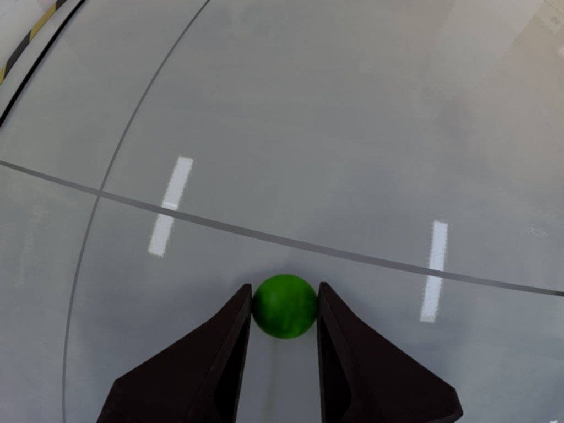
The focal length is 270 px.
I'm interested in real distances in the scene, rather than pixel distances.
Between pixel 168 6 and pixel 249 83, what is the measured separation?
0.163 m

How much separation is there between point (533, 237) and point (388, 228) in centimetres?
13.9

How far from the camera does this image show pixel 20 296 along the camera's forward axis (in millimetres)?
133

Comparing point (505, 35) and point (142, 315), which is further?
point (505, 35)

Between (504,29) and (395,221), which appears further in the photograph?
(504,29)

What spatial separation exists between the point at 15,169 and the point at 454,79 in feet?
1.361

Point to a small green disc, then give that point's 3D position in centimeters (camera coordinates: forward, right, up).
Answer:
(287, 307), at (10.9, 0.2, -4.1)

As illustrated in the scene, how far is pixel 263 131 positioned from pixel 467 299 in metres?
0.172

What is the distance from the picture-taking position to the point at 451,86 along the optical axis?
0.179 metres

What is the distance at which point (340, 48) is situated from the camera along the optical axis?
0.185 metres

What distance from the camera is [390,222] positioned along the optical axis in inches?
5.88

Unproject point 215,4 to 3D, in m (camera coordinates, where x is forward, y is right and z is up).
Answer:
(0.205, -0.066, 0.207)

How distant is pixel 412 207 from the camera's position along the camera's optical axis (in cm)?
15.2

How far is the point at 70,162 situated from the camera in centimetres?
16.1

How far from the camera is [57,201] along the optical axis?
153 mm

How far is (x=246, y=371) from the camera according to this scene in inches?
5.05

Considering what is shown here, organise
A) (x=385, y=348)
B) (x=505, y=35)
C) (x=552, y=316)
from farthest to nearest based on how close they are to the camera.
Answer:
1. (x=505, y=35)
2. (x=552, y=316)
3. (x=385, y=348)

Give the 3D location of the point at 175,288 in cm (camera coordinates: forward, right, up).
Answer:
(14.0, -6.0, -4.4)
